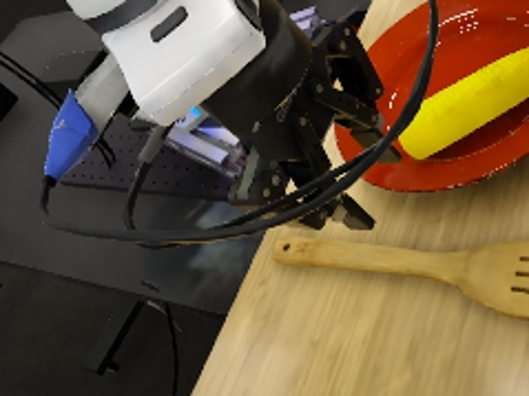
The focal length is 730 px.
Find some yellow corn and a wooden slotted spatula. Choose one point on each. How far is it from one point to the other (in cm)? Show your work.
Yellow corn: pixel (521, 78), depth ≈ 59.0 cm
Wooden slotted spatula: pixel (496, 266), depth ≈ 51.6 cm
Offset in the image plane ≈ 14.3 cm
Depth offset = 59.0 - 51.6 = 7.4 cm
Straight-line distance = sqrt(offset in the image plane^2 + depth offset^2) = sqrt(14.3^2 + 7.4^2) = 16.1 cm
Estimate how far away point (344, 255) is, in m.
0.595
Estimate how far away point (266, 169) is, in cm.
42.0
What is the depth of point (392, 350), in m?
0.526
